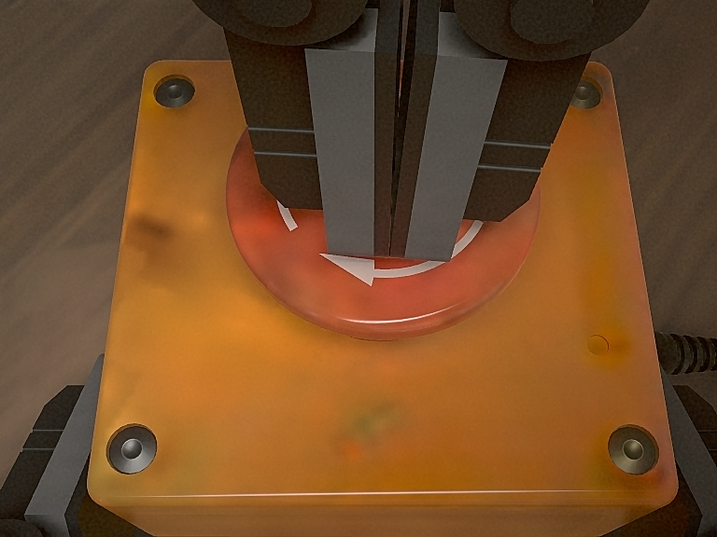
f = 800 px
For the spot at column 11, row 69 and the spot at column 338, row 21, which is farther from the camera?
the spot at column 11, row 69
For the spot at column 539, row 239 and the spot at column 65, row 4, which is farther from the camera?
the spot at column 65, row 4
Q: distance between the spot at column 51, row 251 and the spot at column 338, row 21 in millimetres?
151 millimetres
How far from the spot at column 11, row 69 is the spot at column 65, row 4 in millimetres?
25 millimetres
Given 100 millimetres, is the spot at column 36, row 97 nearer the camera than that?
no
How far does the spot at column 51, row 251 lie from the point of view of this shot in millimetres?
187 millimetres
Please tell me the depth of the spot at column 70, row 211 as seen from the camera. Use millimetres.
191 millimetres
